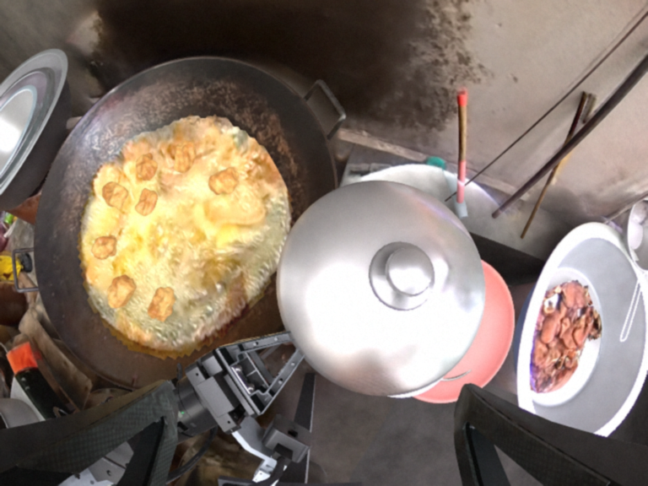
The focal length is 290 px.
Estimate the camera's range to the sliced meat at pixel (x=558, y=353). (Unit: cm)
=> 66.8 centimeters
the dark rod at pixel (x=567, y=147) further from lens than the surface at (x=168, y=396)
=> yes
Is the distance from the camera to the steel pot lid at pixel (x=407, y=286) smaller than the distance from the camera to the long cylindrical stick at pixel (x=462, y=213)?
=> yes
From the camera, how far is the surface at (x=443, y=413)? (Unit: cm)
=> 114.2 centimeters
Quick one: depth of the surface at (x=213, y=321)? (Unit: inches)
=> 18.6 inches
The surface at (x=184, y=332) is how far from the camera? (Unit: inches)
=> 18.3 inches
